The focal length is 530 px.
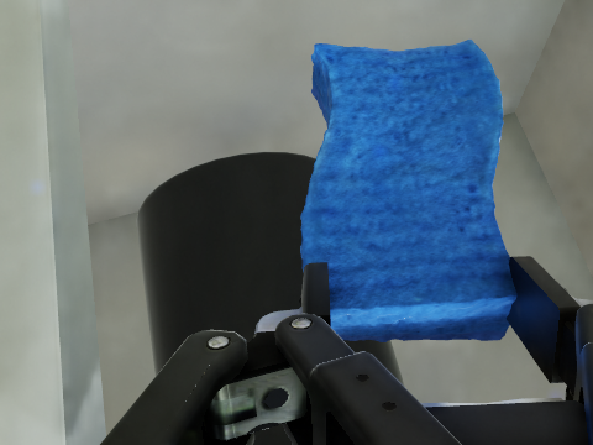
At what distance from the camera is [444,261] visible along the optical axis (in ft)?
0.537

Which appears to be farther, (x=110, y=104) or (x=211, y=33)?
(x=110, y=104)

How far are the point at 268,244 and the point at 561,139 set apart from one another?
51.7 cm

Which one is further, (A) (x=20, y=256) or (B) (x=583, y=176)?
(B) (x=583, y=176)

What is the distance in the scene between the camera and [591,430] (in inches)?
3.08

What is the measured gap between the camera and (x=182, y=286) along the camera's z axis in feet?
1.130

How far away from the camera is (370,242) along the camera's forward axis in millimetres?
170

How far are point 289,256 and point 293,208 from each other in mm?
36

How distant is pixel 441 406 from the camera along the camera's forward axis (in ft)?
0.312

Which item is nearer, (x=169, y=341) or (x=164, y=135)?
(x=169, y=341)

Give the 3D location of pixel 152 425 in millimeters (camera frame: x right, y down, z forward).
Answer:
(-24, 34, 91)

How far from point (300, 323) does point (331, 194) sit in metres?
0.067

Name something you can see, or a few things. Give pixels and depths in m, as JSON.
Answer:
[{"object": "blue sponge", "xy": [418, 113], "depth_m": 0.195}]

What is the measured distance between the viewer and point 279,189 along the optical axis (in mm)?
359

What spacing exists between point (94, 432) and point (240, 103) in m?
0.543

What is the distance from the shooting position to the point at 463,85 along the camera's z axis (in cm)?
19.8

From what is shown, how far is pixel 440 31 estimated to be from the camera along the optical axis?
0.594 metres

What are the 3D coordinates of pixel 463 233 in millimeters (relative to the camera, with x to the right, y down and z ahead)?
(54, 3, 168)
